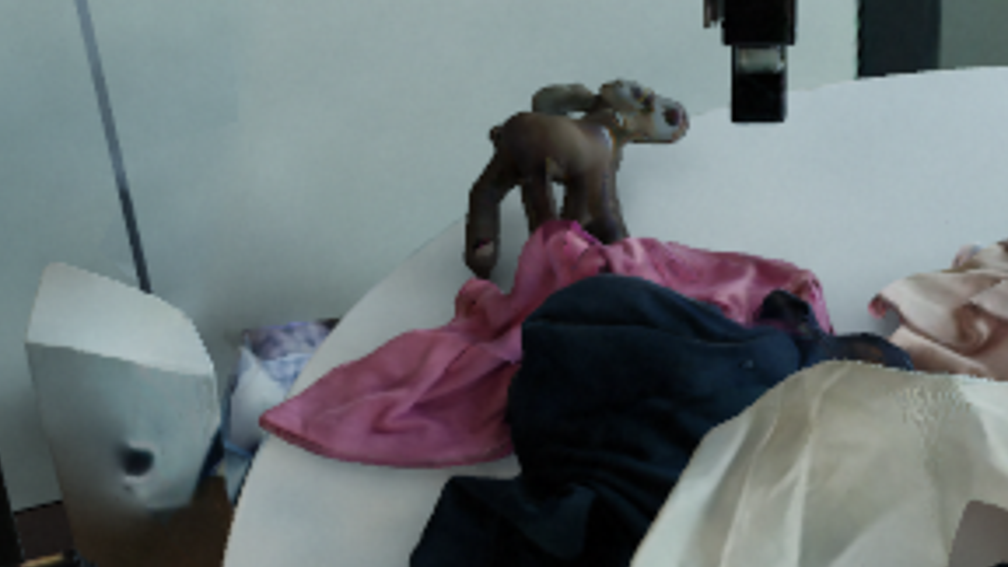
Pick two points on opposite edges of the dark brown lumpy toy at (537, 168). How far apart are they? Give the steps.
Real size ≈ 10.1 cm
Edges: (490, 142), (622, 215)
Size in pixels = √((622 − 490)² + (215 − 142)²) = 151 px
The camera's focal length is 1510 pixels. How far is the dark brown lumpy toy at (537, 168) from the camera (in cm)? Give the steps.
Distance = focal length × real size / size in pixels = 1510 × 10.1 / 151 = 101.0 cm
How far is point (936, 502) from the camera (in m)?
0.557
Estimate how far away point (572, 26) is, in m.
1.930
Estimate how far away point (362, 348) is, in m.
0.917
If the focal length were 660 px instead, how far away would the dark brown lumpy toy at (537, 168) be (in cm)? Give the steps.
Distance = focal length × real size / size in pixels = 660 × 10.1 / 151 = 44.1 cm
